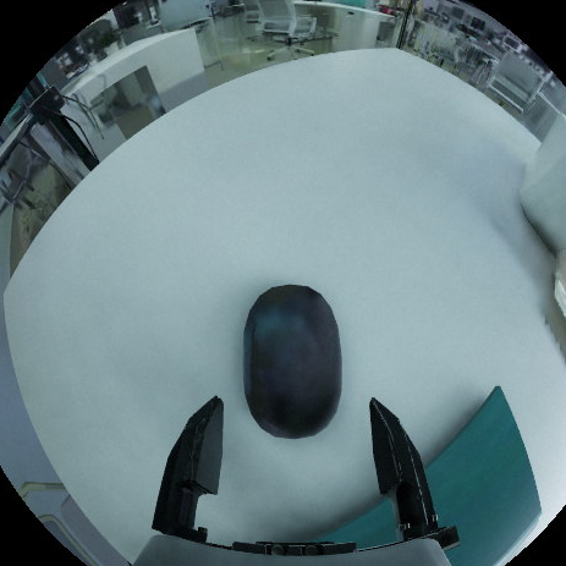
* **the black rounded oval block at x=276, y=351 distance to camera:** 12.5 cm
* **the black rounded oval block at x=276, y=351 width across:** 6.1 cm
